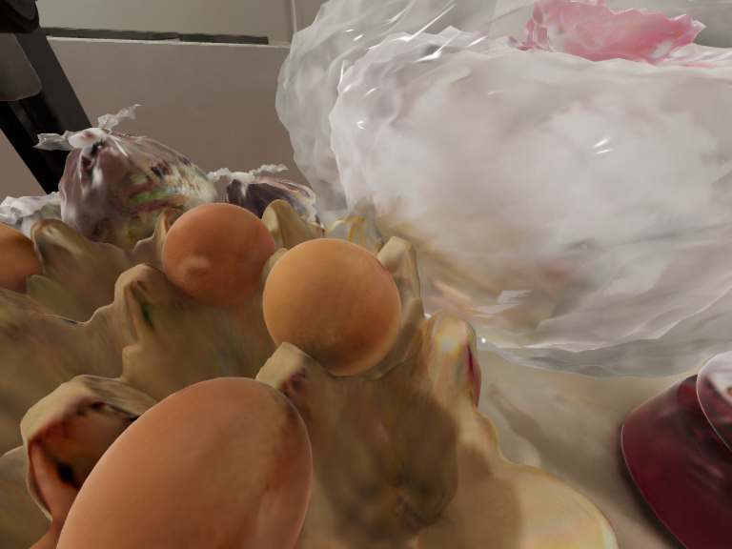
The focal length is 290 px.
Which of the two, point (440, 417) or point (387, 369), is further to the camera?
point (387, 369)

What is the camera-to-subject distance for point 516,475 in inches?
2.52

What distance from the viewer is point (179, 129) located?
149.9cm

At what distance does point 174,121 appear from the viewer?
4.835 feet

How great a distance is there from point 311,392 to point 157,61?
6.078 feet

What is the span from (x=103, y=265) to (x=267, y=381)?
0.12m

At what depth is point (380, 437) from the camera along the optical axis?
0.329ft

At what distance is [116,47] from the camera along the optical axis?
1.26 metres

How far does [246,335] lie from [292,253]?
5.8 cm

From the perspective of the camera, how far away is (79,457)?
6.2 cm

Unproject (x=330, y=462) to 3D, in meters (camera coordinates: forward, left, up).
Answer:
(0.084, 0.010, -0.055)

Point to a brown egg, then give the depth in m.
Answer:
(309, 280), 0.075 m

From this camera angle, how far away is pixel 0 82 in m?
0.43

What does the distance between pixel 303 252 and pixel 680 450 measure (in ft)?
0.54

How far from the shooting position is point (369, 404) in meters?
0.09

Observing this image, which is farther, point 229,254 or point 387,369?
point 387,369

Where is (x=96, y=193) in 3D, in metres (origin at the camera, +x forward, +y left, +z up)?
(0.137, 0.127, 0.039)

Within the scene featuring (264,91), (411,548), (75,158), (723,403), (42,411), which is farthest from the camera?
(264,91)
